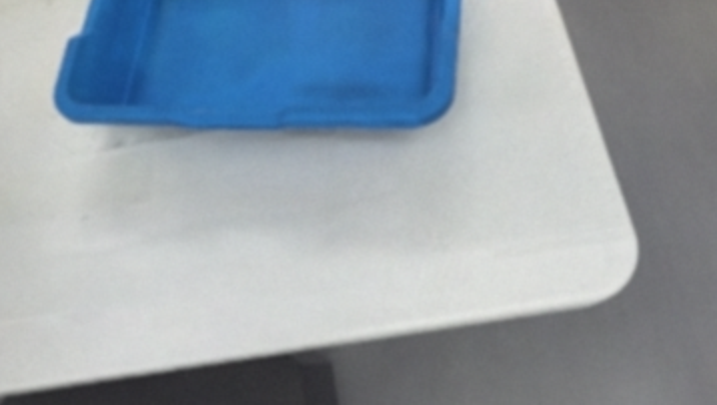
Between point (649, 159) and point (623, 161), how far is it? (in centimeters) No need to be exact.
5cm
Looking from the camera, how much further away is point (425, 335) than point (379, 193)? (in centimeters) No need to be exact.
69cm
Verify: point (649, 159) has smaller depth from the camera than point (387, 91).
No
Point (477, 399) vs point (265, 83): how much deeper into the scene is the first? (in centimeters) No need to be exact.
59cm
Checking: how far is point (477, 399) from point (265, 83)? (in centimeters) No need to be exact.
82cm
